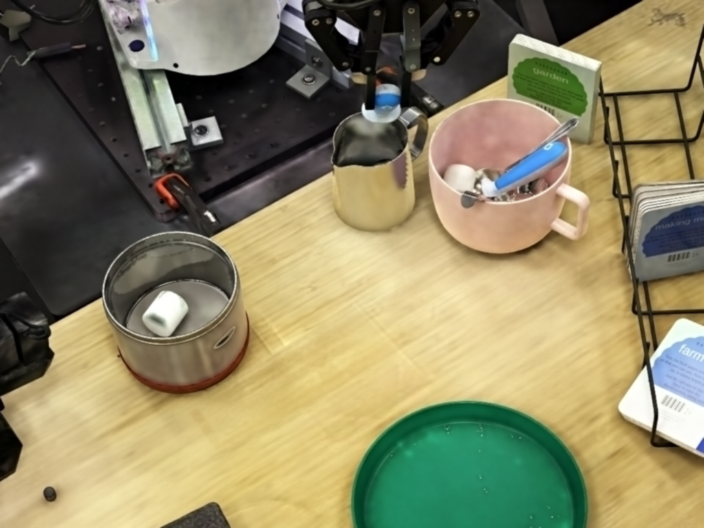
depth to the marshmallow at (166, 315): 1.22 m
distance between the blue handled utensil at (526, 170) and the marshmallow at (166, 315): 0.34 m
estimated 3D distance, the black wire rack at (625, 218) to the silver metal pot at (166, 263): 0.40 m
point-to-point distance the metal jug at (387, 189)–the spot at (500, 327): 0.16 m
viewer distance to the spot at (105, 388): 1.24 m
